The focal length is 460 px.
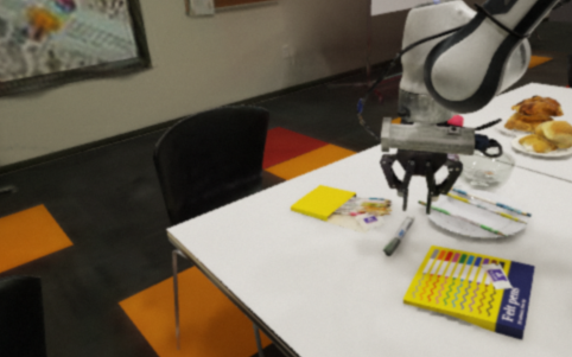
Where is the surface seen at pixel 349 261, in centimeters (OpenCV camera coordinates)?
(11.2, 14.7, 81.2)

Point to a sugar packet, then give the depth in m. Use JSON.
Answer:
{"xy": [369, 217], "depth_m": 0.924}

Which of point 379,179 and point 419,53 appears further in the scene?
point 379,179

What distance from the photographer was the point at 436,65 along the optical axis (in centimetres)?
58.3

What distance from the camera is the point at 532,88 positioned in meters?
1.676

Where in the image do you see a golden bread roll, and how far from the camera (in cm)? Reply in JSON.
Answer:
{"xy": [567, 136], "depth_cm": 113.9}

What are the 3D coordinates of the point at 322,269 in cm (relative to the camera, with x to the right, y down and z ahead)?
(6.3, 15.9, 79.5)

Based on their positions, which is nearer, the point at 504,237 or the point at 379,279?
the point at 379,279

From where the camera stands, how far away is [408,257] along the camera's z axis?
31.85 inches

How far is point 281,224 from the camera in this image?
940 millimetres

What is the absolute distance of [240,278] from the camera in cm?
79.0

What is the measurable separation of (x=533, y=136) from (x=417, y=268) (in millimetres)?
629

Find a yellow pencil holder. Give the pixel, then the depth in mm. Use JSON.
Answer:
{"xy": [321, 197], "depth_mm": 1010}

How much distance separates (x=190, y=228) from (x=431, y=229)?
19.05 inches

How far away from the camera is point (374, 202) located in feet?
3.217

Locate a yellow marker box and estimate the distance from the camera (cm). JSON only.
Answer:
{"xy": [452, 269], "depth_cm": 74.6}

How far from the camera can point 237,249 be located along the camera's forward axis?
86.9cm

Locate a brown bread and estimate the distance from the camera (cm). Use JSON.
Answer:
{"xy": [553, 108], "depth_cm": 125.5}

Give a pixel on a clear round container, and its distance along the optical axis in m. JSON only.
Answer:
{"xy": [488, 178], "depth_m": 0.968}

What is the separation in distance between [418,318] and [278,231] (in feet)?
1.097

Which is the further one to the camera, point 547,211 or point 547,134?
point 547,134

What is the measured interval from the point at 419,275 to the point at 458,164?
0.196m

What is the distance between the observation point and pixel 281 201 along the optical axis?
3.386ft
